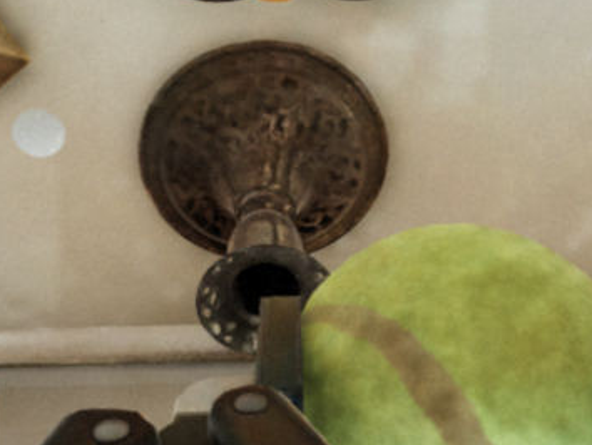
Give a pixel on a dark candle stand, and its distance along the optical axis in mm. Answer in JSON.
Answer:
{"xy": [293, 183], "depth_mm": 306}

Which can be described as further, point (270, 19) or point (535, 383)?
point (270, 19)

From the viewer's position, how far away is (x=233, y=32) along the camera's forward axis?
310 mm

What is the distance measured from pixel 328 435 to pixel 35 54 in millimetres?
218

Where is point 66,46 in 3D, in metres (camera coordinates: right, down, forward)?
(-0.081, -0.062, 0.310)

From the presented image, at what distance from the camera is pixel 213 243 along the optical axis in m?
0.352

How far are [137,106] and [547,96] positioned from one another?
0.496ft

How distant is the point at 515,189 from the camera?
0.350 meters

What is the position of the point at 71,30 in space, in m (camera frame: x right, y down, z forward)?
(-0.078, -0.067, 0.307)

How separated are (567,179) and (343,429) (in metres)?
0.239

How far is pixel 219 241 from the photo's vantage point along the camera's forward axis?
350 mm

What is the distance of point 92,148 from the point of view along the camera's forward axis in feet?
1.092

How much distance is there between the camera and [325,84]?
0.314 m

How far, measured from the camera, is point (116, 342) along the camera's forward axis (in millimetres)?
374

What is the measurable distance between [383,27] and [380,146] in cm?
4.5

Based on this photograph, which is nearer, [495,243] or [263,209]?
[495,243]

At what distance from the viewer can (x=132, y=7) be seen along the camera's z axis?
0.303 metres

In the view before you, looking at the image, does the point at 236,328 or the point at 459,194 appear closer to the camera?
the point at 236,328
